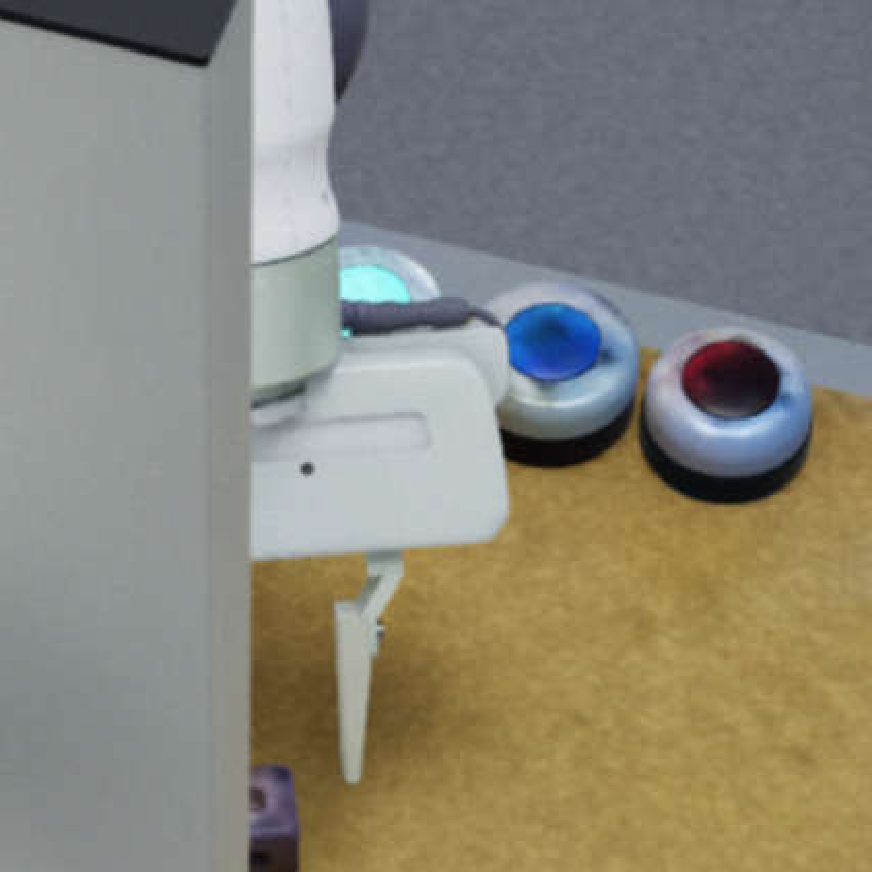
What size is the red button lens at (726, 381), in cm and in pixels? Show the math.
True size ≈ 3.9 cm
Endpoints: (682, 381), (779, 381)
Size in pixels = 779 − 682 = 97 px
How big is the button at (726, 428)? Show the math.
True size ≈ 7.4 cm
Endpoints: (726, 325), (726, 505)
Size in pixels = 505 − 325 = 180 px
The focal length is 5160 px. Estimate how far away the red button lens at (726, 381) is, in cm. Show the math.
Distance = focal length × true size ÷ size in pixels = 5160 × 3.9 ÷ 97 = 207.5 cm
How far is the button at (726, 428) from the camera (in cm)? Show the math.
Distance = focal length × true size ÷ size in pixels = 5160 × 7.4 ÷ 180 = 212.1 cm
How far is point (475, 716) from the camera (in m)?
2.054
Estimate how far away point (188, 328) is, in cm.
144.2
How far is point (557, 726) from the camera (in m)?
2.050
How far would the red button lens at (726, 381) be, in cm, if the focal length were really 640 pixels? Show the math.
Distance = focal length × true size ÷ size in pixels = 640 × 3.9 ÷ 97 = 25.7 cm
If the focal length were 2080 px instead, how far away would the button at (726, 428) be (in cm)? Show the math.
Distance = focal length × true size ÷ size in pixels = 2080 × 7.4 ÷ 180 = 85.5 cm
